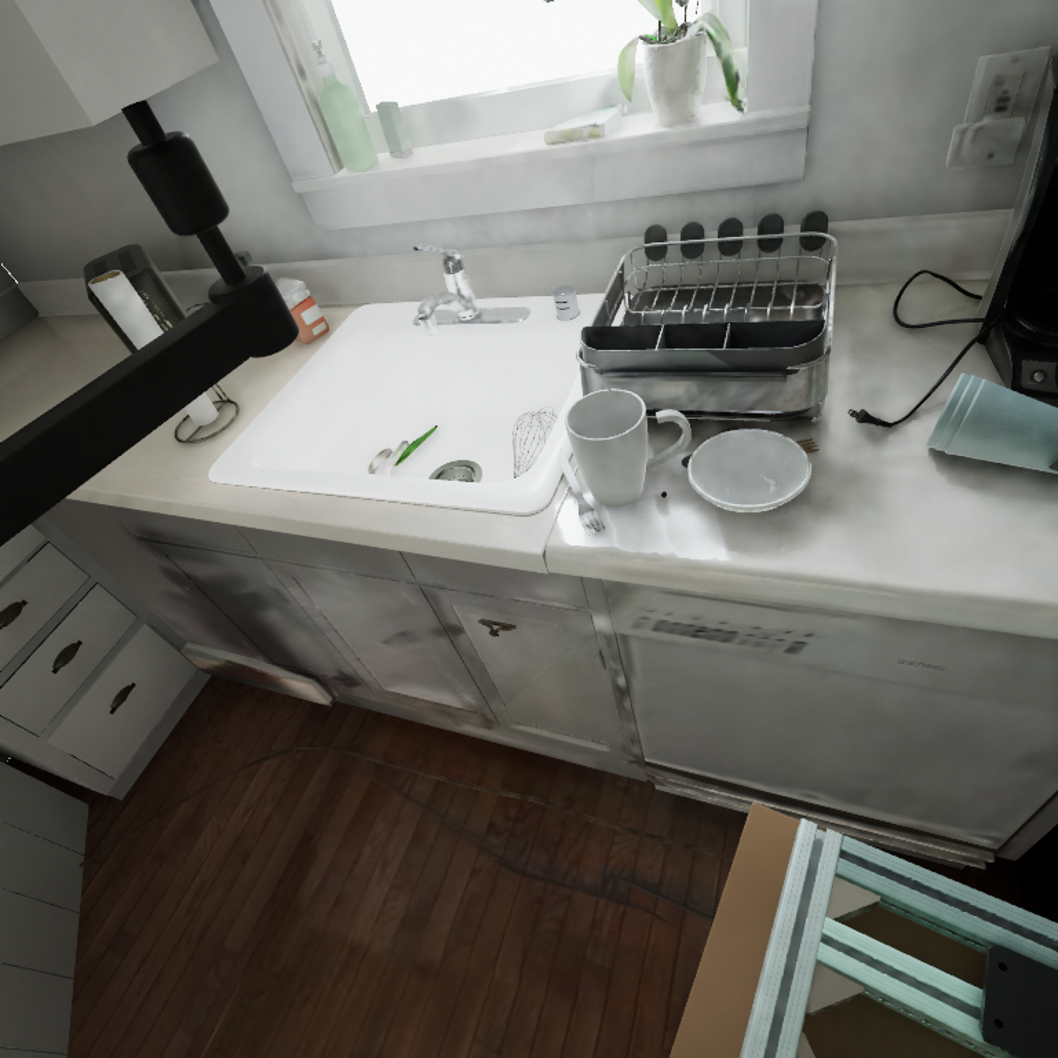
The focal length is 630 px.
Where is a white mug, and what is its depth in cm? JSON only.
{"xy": [612, 426], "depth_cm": 82.0}
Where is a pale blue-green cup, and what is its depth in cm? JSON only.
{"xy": [1015, 416], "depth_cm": 68.1}
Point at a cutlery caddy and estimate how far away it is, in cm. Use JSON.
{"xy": [759, 339], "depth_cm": 77.6}
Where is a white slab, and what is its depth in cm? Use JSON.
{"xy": [602, 124], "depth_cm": 99.7}
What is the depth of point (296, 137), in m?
1.189
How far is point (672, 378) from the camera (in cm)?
78.8
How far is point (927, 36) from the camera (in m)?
0.815
